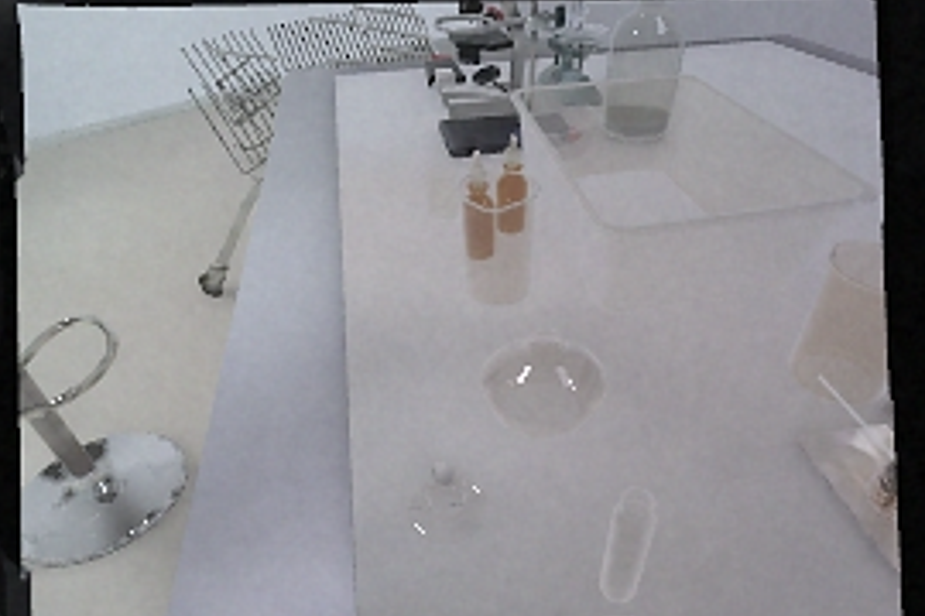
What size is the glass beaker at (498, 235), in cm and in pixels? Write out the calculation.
True size: about 12.5 cm
Edges: (498, 168), (498, 307)
Apparent size = 307 - 168 = 139 px
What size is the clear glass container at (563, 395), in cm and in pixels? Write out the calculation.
True size: about 7.9 cm
Edges: (503, 424), (582, 345)
Apparent size = sqrt((582 - 503)^2 + (424 - 345)^2) = 112 px
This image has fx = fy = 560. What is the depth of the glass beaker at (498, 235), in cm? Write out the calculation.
Depth = focal length * true size / apparent size = 560 * 12.5 / 139 = 50.4 cm
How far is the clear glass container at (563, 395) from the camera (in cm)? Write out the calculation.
Depth = focal length * true size / apparent size = 560 * 7.9 / 112 = 39.5 cm
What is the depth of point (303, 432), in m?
0.41
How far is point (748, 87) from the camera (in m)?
1.04
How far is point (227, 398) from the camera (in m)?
0.44
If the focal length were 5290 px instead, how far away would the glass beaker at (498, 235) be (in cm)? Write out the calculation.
Depth = focal length * true size / apparent size = 5290 * 12.5 / 139 = 475.7 cm
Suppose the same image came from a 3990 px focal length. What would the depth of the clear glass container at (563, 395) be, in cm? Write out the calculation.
Depth = focal length * true size / apparent size = 3990 * 7.9 / 112 = 281.4 cm
